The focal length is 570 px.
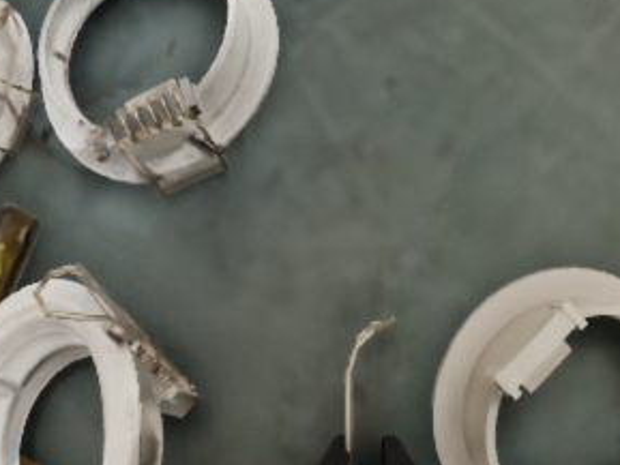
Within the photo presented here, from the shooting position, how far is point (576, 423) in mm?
110

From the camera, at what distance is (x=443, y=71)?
0.396ft

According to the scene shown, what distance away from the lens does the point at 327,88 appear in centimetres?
12.2

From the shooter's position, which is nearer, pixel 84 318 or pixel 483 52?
pixel 84 318

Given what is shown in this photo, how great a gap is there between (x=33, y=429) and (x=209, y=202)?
7.0 centimetres

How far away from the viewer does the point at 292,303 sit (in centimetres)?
11.8

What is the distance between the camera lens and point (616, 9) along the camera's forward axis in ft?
0.391

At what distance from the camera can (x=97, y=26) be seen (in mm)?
130

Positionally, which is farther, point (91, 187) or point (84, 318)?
point (91, 187)

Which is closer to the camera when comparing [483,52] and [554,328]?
[554,328]

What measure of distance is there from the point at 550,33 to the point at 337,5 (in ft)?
0.165

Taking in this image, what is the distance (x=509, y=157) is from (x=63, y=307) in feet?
0.315

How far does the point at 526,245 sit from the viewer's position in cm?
11.5

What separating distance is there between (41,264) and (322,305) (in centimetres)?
6.7

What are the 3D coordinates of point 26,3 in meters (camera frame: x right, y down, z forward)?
(-0.077, -0.063, 0.133)

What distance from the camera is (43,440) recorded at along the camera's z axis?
0.119 meters

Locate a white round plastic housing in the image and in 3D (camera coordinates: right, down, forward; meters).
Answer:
(466, 403), at (0.032, 0.035, 0.107)

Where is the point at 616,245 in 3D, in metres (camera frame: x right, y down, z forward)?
(0.068, 0.002, 0.113)
